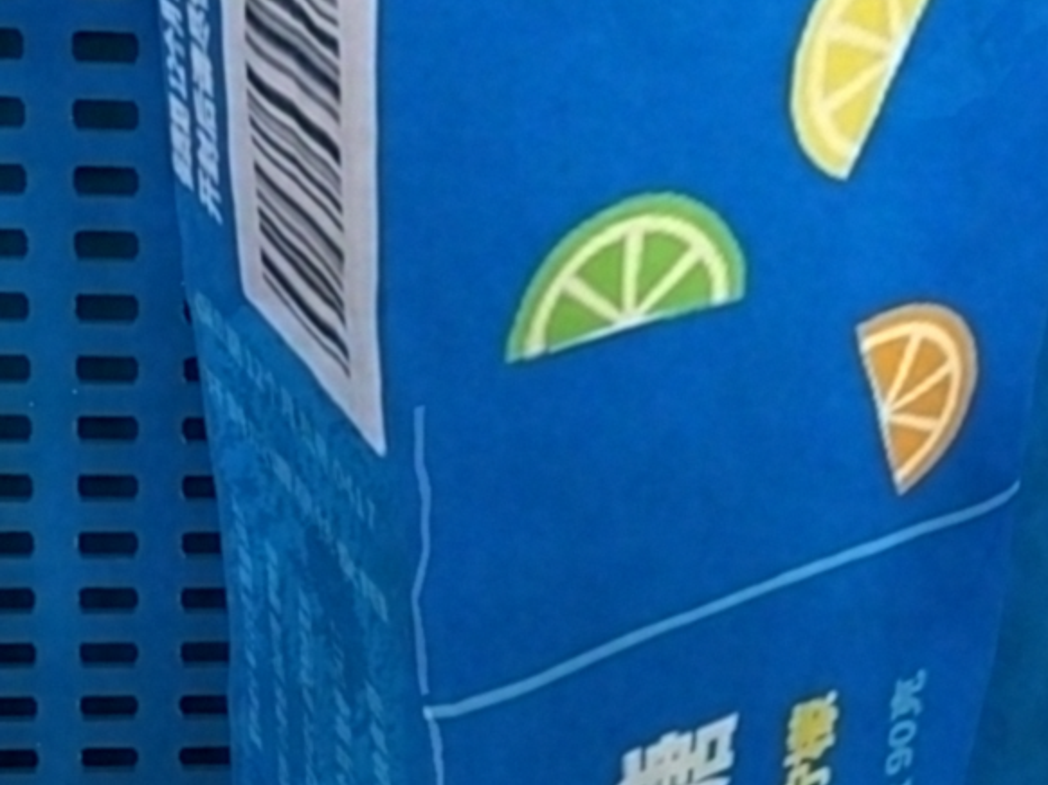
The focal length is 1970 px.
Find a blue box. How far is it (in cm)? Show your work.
Position in the image: (701, 530)
Edge pixels: (184, 280), (1042, 343)
Size in the image = √((1042 - 184)² + (343 - 280)²) = 860 px
True size ≈ 7.2 cm
Depth = focal length × true size / size in the image = 1970 × 7.2 / 860 = 16.5 cm
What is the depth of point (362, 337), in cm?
13.4
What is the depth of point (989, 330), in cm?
16.1
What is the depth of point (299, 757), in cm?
18.0
